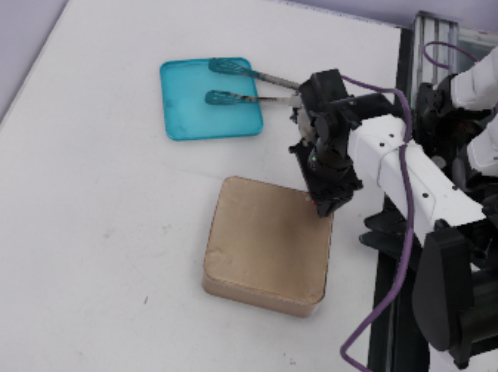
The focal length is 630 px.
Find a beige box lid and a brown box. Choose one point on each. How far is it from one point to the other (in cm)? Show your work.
Beige box lid: at (263, 260), depth ≈ 96.5 cm
Brown box: at (238, 294), depth ≈ 96.5 cm
Offset in the image plane ≈ 6.5 cm
Depth offset = 96.5 - 96.5 = 0.0 cm
Distance = sqrt(offset in the image plane^2 + depth offset^2) = sqrt(6.5^2 + 0.0^2) = 6.5 cm
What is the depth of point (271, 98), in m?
1.19
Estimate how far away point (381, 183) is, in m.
0.72
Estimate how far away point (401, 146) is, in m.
0.69
